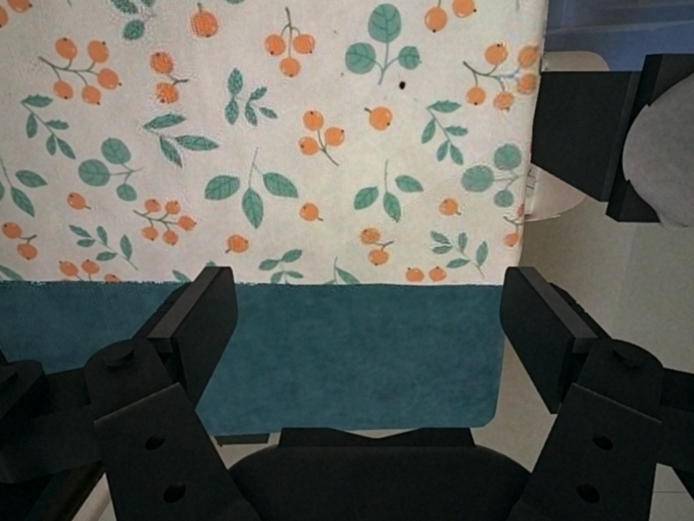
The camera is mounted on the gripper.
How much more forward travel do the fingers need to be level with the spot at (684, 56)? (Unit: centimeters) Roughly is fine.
Approx. 28 cm.
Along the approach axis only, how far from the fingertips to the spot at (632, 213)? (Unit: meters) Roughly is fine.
That'd be 0.28 m.
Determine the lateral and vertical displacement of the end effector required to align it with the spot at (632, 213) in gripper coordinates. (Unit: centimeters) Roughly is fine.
You'd move 29 cm right and 7 cm down.
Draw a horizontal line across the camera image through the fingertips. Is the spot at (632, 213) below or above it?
The spot at (632, 213) appears above the fingertips in the camera image.
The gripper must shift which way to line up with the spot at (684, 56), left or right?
Right, that's it.
